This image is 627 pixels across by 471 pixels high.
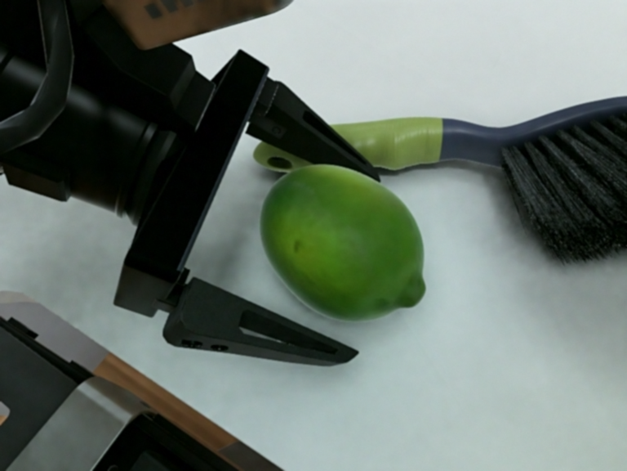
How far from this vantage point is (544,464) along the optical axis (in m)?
0.140

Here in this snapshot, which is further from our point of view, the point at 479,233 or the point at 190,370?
the point at 479,233

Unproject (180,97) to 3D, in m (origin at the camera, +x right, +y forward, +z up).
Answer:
(-0.041, 0.116, 0.043)

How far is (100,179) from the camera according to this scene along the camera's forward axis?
0.397ft

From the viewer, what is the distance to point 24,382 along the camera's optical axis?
0.954 feet

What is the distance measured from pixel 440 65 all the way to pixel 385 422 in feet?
0.859

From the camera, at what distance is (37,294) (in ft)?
0.696

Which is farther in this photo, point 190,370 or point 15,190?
point 15,190

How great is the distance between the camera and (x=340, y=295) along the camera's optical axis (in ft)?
0.457

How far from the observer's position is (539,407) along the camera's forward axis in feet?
0.494

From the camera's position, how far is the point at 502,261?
19.0cm

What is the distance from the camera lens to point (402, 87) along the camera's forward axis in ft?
0.926

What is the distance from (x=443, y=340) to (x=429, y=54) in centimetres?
23.9

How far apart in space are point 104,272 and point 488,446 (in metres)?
0.211

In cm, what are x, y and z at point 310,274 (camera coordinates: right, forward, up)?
(-0.1, 14.1, -1.5)

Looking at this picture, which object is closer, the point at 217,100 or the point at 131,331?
the point at 217,100

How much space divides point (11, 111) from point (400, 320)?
6.55 inches
